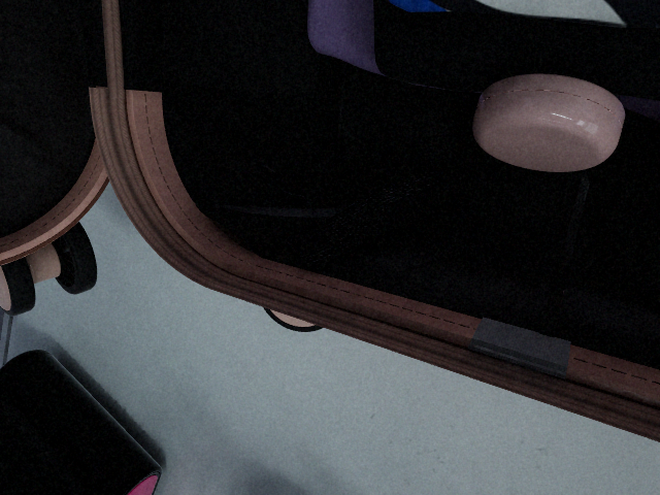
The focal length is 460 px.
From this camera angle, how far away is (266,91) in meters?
0.264

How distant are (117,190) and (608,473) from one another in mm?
302

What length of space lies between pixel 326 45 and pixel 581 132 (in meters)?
0.142

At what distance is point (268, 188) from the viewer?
0.256 meters

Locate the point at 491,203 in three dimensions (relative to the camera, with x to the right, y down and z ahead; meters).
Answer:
(0.085, -0.023, 0.243)

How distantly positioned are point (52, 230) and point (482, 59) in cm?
22.3

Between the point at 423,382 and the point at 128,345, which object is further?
the point at 128,345

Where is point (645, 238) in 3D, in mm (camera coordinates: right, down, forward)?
(134, -4, 197)

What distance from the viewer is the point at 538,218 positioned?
0.764 feet

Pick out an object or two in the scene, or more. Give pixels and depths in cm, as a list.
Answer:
- pink round cosmetic compact [553,116]: 17.1 cm

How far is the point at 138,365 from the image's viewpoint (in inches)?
17.99

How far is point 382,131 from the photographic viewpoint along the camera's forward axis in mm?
259

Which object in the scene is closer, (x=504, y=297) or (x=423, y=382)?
(x=504, y=297)

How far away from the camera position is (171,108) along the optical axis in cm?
24.0

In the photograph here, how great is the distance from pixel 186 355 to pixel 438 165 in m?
0.289

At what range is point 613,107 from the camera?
172 mm

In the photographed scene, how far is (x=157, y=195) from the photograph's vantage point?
227mm

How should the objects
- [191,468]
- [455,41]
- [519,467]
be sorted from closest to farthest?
[455,41], [519,467], [191,468]
